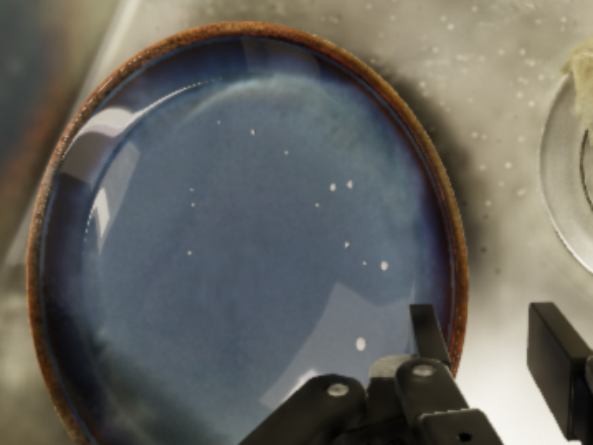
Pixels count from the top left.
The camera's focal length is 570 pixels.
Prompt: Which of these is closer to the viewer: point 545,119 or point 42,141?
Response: point 545,119

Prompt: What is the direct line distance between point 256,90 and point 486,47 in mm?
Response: 103

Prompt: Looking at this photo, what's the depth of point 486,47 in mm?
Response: 229

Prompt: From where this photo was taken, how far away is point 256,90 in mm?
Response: 262

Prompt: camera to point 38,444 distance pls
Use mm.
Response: 317

